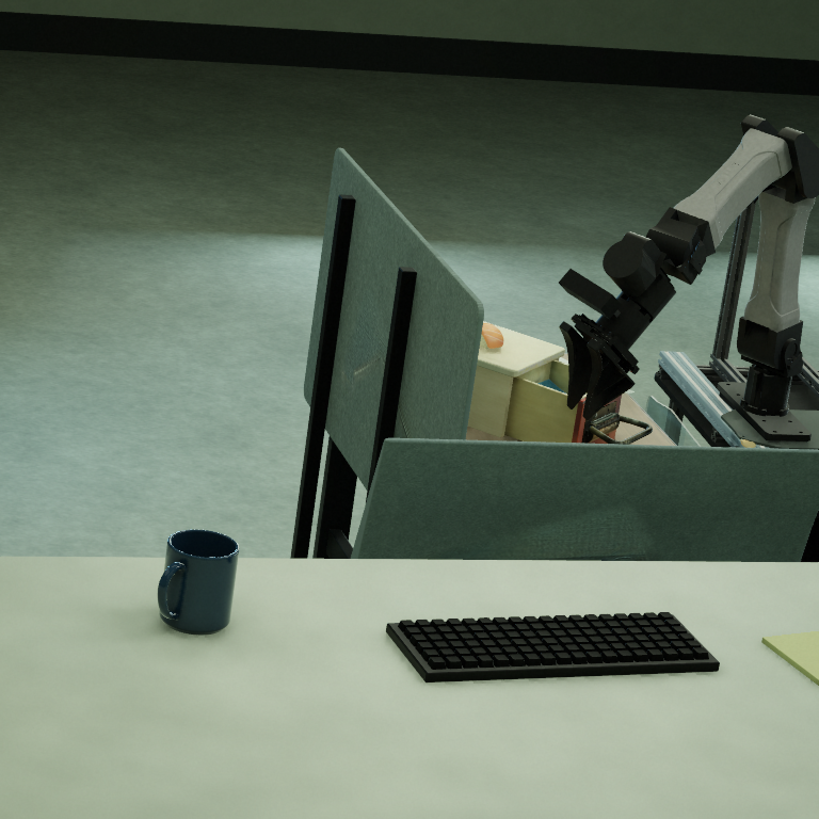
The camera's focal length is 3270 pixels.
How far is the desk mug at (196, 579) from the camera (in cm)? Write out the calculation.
True size ≈ 12.1 cm
Endpoints: (190, 634), (203, 530)
Size in the image = √((203 − 190)² + (634 − 530)²) = 105 px
Distance from the camera = focal length × true size ÷ size in the image = 3270 × 12.1 ÷ 105 = 376.8 cm
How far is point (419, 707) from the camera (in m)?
3.52
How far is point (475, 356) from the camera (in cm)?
413.1
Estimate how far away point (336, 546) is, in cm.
478.6
